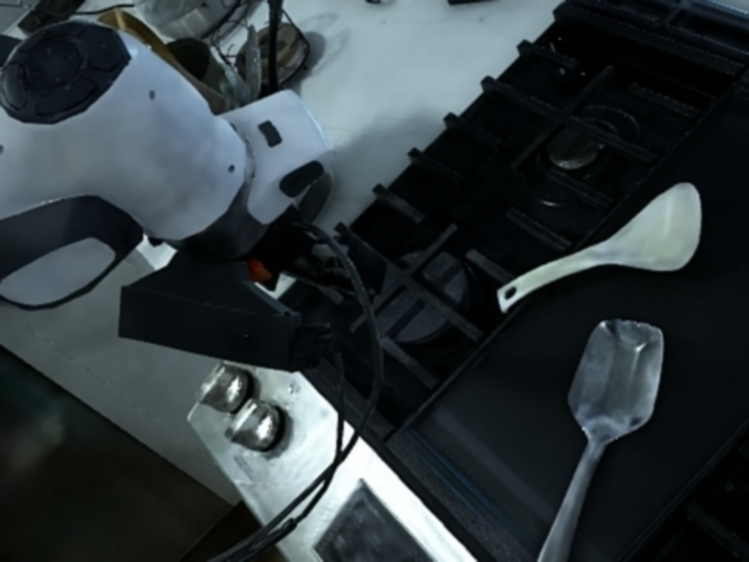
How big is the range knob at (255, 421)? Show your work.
Actual span ≈ 4.9 cm
Endpoints: (243, 446), (266, 401)
Span in the image = √((266 − 243)² + (446 − 401)²) = 51 px
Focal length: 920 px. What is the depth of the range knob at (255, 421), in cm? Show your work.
Depth = focal length × actual span ÷ span in the image = 920 × 4.9 ÷ 51 = 88.4 cm
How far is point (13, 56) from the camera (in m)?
0.488
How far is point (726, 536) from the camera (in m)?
0.643
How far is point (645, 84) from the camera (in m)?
0.976
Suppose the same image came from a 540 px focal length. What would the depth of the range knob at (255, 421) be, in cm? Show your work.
Depth = focal length × actual span ÷ span in the image = 540 × 4.9 ÷ 51 = 51.9 cm
